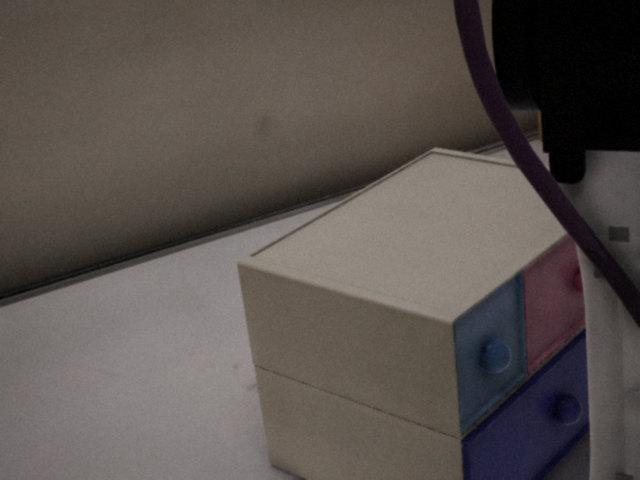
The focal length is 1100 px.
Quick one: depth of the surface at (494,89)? ~309 mm
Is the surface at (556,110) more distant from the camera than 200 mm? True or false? true
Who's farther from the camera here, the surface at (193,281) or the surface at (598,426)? the surface at (193,281)
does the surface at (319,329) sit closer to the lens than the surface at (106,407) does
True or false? true
